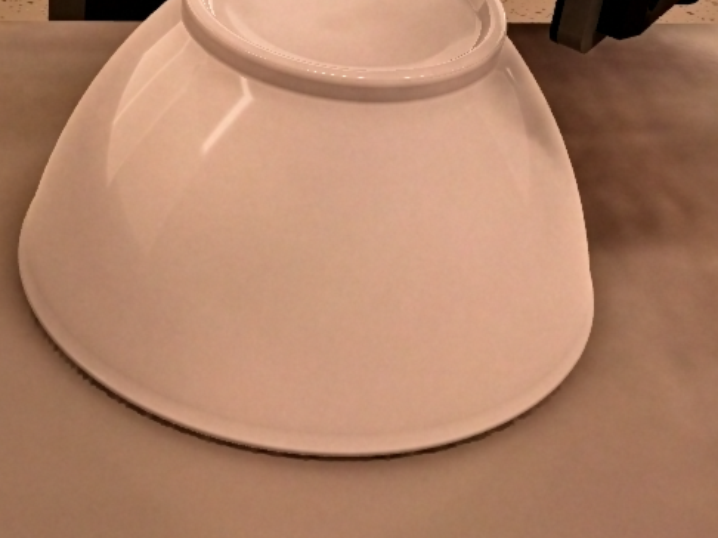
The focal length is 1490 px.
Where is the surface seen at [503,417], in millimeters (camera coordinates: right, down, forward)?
(29, 30, 296)

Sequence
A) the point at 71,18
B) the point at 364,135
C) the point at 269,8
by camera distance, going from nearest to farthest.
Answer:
the point at 364,135 < the point at 269,8 < the point at 71,18

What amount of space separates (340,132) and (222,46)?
28 mm

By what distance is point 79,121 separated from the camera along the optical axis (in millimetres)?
305

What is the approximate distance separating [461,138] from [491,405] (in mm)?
54

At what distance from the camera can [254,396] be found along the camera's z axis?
279mm

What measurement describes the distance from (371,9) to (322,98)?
3.6cm

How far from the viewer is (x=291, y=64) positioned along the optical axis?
271 millimetres

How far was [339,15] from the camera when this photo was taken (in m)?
0.297

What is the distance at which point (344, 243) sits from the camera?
0.895 ft

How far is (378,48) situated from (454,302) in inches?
2.03

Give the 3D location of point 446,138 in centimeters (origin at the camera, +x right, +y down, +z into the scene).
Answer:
(1.6, -2.4, 27.9)

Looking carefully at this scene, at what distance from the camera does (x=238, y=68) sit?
0.907ft

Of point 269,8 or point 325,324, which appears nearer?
point 325,324

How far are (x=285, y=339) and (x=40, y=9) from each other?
78.59 inches

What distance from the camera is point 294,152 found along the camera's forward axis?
0.272 meters

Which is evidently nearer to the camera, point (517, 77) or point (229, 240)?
point (229, 240)

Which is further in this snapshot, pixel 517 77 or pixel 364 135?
pixel 517 77

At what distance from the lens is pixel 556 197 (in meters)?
0.301

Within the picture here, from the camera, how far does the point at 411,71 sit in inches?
10.79

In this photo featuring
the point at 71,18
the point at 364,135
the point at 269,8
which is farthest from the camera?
the point at 71,18

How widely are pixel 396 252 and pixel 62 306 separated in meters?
0.070

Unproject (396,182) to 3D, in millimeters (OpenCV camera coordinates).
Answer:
(7, -16, 274)
